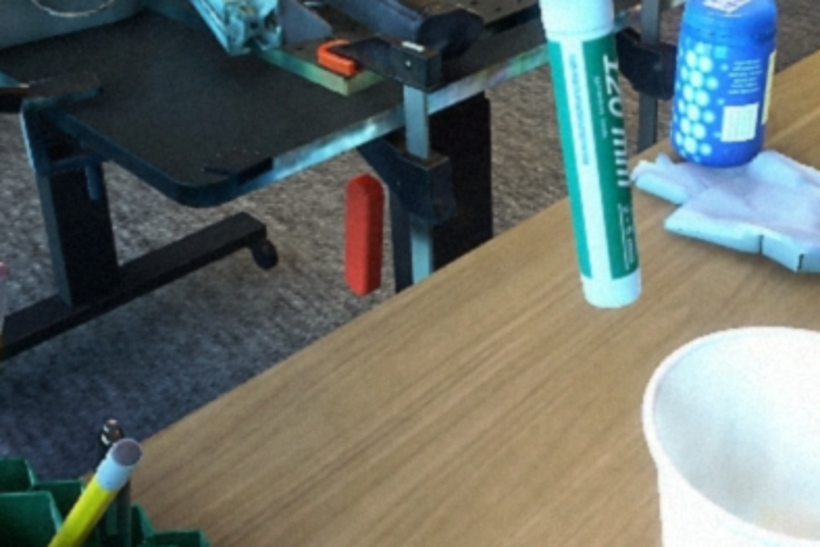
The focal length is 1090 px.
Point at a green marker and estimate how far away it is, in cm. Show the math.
Position in the image: (600, 121)
Edges: (561, 151), (626, 143)
Span in the image = √((626 - 561)² + (151 - 143)²) = 65 px
True span ≈ 1.8 cm
Depth = focal length × true span / span in the image = 1090 × 1.8 / 65 = 30.2 cm
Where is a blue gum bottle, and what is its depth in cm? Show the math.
Position in the image: (706, 105)
Edges: (676, 72), (771, 80)
Span in the image = √((771 - 676)² + (80 - 72)²) = 95 px
True span ≈ 5.5 cm
Depth = focal length × true span / span in the image = 1090 × 5.5 / 95 = 63.1 cm
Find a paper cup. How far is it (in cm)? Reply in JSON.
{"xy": [773, 437], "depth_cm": 35.2}
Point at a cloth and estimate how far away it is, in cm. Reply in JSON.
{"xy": [789, 213], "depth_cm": 58.8}
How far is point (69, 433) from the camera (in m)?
1.51
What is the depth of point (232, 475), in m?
0.43
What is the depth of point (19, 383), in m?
1.60
